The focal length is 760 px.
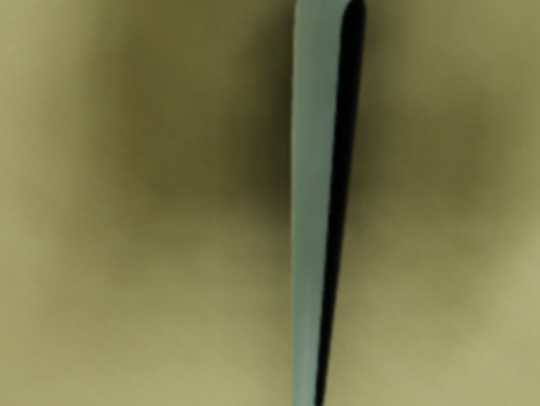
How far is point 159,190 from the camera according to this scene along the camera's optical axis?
17.7cm

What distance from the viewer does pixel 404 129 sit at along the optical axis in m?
0.170

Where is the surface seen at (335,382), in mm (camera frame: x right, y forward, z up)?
(17, 195, -47)

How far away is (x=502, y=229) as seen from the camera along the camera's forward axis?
17.8 centimetres

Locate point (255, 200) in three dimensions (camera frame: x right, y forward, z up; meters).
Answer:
(-0.003, 0.177, 0.000)

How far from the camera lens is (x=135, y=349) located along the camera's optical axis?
0.192 meters

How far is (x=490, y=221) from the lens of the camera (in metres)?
0.178

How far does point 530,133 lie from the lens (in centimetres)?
17.0

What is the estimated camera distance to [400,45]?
164 millimetres

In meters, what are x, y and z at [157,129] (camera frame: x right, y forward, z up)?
(-0.025, 0.171, 0.016)

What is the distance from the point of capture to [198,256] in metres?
0.182

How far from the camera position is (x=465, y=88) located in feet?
0.547
